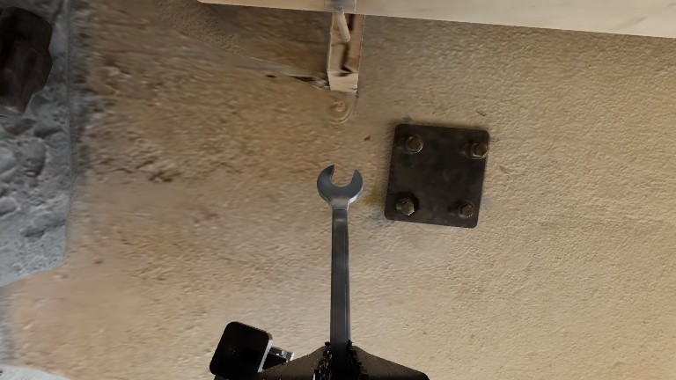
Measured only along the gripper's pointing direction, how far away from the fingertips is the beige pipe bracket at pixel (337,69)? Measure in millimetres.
114 millimetres
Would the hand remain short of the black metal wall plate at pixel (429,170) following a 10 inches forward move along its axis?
No
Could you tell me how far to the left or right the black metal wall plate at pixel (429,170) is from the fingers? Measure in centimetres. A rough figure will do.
11 centimetres right
